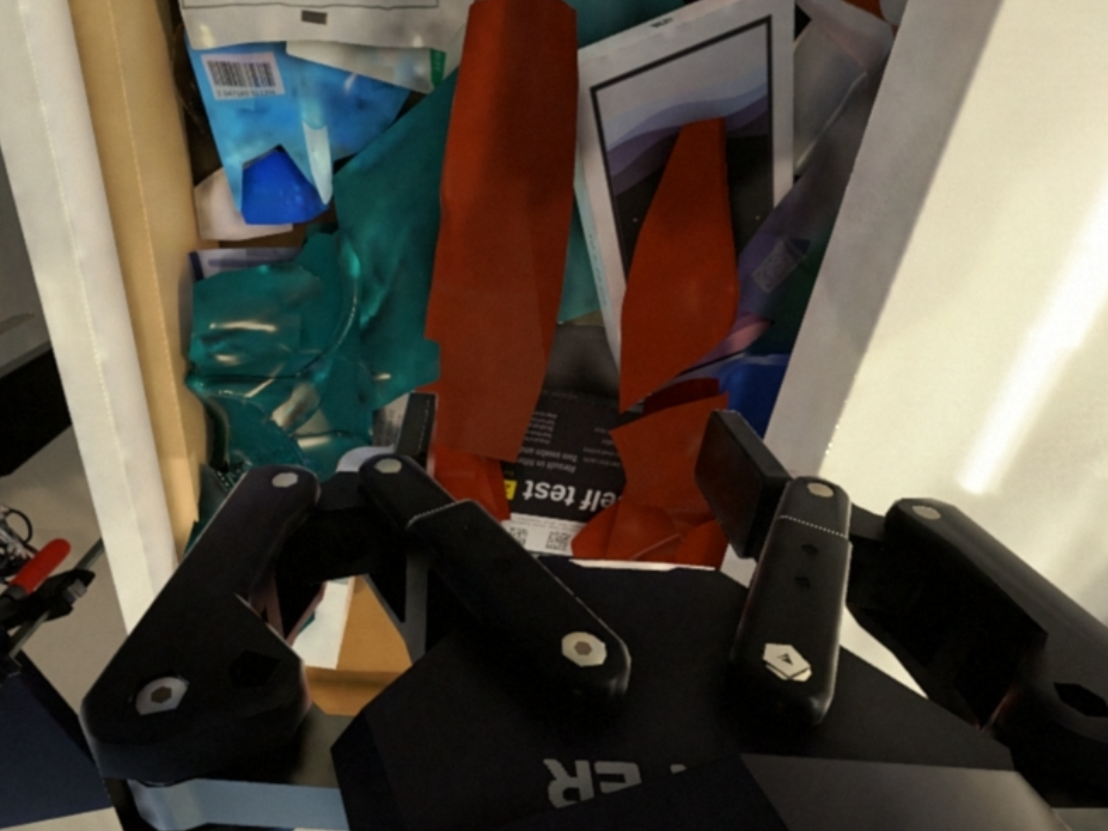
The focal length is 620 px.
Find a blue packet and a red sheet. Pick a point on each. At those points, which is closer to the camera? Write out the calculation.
Blue packet: at (339, 114), depth: about 29.0 cm
Red sheet: at (504, 59), depth: about 23.6 cm
Comparison: 23.6 < 29.0
Closer to the camera: red sheet
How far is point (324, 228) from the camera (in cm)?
31.7
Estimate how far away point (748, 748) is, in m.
0.073
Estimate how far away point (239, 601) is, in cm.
8.5
